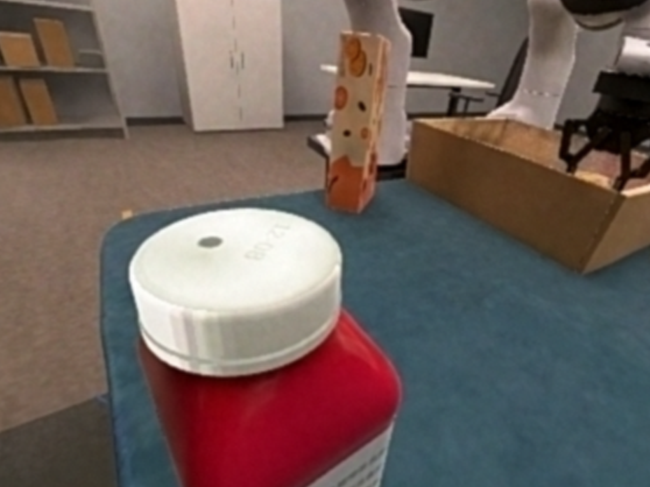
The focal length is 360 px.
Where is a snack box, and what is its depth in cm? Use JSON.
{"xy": [349, 134], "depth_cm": 47.6}
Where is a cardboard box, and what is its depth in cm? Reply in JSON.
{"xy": [591, 223], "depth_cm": 41.7}
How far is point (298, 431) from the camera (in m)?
0.07
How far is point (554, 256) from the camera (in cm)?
46.7
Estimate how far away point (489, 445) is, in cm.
23.9
